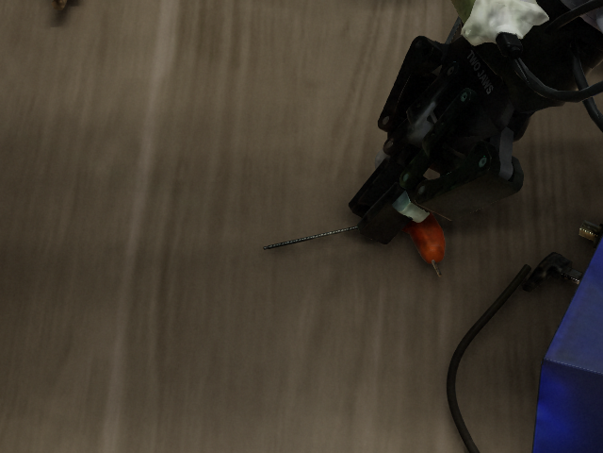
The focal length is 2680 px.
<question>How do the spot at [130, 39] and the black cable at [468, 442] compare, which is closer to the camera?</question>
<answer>the black cable at [468, 442]</answer>
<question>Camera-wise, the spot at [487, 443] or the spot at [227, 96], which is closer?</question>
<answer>the spot at [487, 443]</answer>
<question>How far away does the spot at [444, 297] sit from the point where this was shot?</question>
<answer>about 148 centimetres</answer>
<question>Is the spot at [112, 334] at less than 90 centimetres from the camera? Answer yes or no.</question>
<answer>no</answer>
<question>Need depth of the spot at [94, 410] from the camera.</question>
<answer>about 141 centimetres</answer>
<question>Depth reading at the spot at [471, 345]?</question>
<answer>about 145 centimetres</answer>
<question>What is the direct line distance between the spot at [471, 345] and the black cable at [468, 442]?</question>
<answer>about 8 centimetres</answer>
